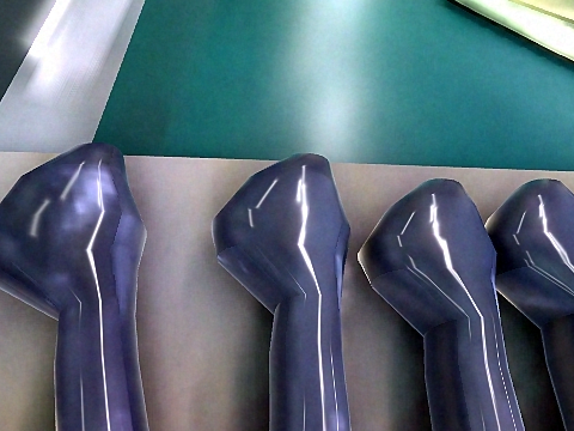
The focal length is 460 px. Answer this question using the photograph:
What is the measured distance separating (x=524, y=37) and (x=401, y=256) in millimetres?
155

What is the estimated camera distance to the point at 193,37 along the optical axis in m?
0.172

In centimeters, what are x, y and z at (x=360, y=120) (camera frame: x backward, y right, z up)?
(-17.5, 2.8, 3.6)

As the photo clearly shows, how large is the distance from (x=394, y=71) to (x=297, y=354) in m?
0.133

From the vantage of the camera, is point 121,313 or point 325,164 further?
point 325,164

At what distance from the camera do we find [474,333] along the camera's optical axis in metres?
0.114

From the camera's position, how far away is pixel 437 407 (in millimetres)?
117

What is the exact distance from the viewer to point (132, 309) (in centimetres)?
10.4

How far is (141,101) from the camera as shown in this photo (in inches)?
6.08

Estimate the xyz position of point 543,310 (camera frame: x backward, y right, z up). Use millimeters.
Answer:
(-136, 74, -27)

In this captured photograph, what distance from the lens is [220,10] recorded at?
7.14 inches

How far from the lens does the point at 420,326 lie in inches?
5.06

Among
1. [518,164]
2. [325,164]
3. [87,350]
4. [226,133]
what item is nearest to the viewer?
[87,350]

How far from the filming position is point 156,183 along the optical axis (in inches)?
5.47

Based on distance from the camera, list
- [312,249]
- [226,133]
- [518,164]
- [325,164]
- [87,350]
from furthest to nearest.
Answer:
[518,164] > [226,133] > [325,164] > [312,249] > [87,350]

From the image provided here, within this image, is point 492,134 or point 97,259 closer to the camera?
point 97,259

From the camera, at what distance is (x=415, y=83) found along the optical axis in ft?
0.625

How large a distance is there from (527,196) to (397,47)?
0.293ft

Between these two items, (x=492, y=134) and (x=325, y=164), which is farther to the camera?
(x=492, y=134)

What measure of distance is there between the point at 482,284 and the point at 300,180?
0.174 ft

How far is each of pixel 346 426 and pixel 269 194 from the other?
5.6 centimetres

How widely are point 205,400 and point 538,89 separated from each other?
0.190 metres

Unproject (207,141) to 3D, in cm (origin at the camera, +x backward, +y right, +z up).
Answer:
(-15.4, -2.7, 2.5)
